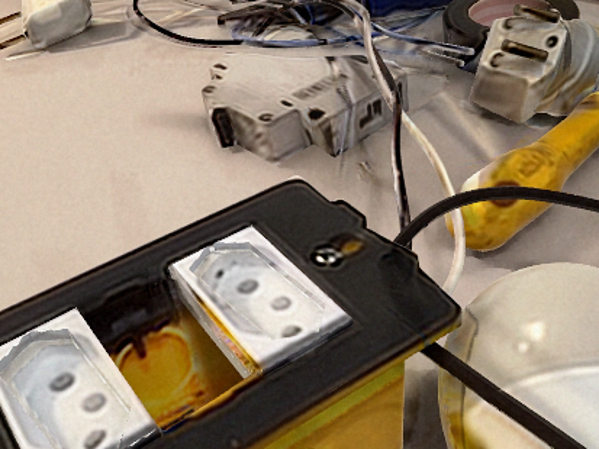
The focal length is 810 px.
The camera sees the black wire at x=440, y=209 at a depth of 0.217 m.
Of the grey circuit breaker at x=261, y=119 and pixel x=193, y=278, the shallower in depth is pixel x=193, y=278.
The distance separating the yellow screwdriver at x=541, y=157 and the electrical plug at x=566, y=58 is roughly 0.060 m.
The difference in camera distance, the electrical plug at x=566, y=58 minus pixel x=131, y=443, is 0.158 m.
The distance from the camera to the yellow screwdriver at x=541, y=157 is 0.275 m.
